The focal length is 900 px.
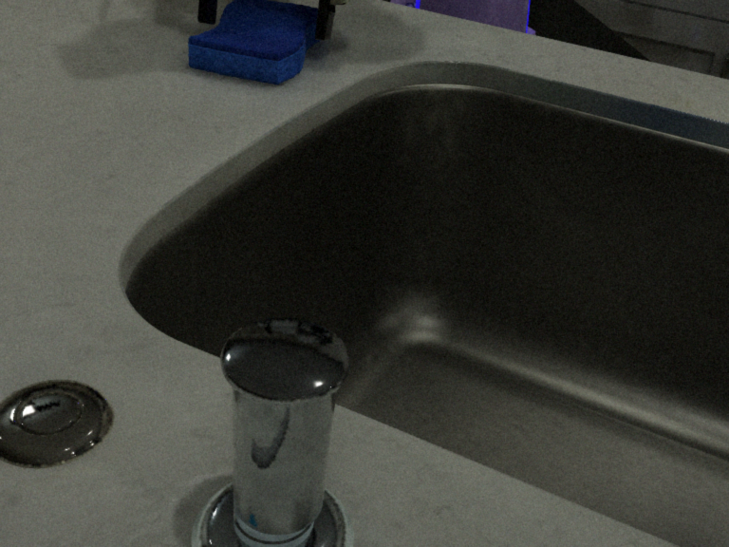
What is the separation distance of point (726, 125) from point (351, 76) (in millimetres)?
271

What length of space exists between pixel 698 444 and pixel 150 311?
0.453 m

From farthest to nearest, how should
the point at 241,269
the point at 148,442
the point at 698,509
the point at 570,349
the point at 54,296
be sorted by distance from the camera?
1. the point at 570,349
2. the point at 698,509
3. the point at 241,269
4. the point at 54,296
5. the point at 148,442

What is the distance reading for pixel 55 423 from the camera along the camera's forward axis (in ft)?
1.094

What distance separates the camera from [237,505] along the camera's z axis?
28.5 cm

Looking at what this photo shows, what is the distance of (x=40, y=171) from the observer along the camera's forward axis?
50.6 centimetres

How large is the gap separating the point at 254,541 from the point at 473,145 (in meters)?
0.499

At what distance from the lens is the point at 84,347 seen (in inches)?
14.99

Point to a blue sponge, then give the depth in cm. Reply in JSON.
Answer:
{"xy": [248, 34], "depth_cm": 64.6}

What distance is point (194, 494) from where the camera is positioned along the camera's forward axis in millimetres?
318

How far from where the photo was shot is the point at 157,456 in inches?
13.06

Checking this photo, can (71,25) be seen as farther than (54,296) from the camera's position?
Yes

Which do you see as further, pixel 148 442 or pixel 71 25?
pixel 71 25

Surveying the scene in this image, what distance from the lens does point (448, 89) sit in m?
0.711

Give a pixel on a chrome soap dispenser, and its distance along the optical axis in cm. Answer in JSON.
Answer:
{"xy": [268, 381], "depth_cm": 24.9}

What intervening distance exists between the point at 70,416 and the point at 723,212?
1.666ft

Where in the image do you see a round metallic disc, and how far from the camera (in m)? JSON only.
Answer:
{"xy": [29, 418], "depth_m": 0.334}

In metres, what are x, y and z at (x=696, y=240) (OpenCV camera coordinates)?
(0.252, -0.025, 0.682)

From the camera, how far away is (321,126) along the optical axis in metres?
0.631

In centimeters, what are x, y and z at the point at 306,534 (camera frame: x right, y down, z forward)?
(-1.9, 8.5, 29.3)
